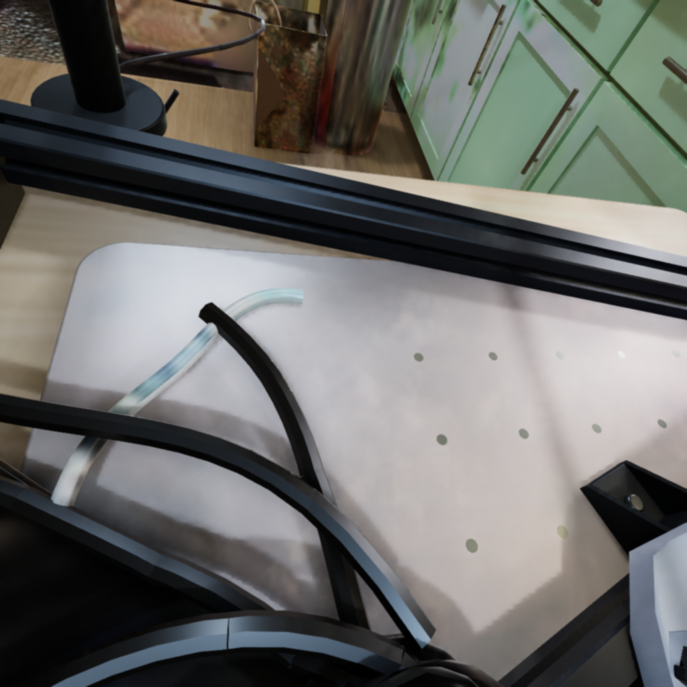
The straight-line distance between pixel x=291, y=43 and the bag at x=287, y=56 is 41 mm.
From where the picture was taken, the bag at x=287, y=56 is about 1334 mm away.
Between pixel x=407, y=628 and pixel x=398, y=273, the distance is 160 mm.
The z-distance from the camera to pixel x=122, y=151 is 187 mm.
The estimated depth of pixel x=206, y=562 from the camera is 126 mm.
